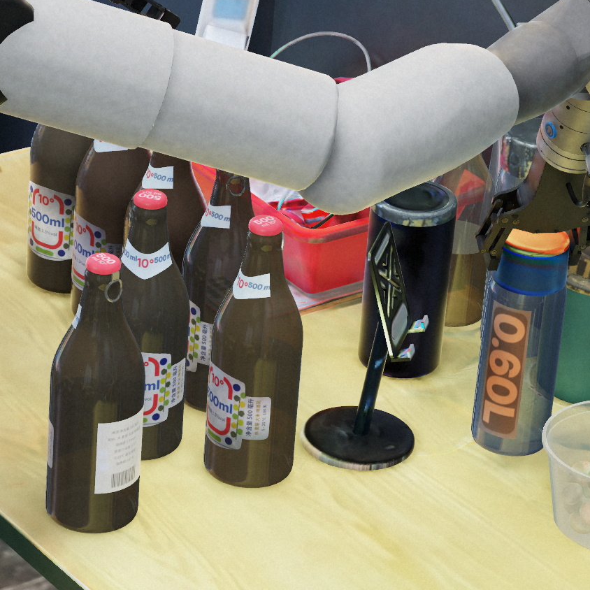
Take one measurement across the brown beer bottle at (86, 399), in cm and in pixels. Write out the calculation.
Real size ≈ 7.5 cm
Opposite edges: (49, 398), (143, 403)
Size in pixels = sqrt((143 - 49)^2 + (403 - 398)^2) = 94 px
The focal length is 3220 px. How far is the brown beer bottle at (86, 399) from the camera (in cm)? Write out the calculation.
Depth = focal length * real size / size in pixels = 3220 * 7.5 / 94 = 256.9 cm
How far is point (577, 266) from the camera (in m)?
2.809
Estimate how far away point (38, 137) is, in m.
2.901
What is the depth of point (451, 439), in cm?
278.9
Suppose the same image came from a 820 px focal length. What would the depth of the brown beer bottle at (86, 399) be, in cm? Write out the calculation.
Depth = focal length * real size / size in pixels = 820 * 7.5 / 94 = 65.4 cm
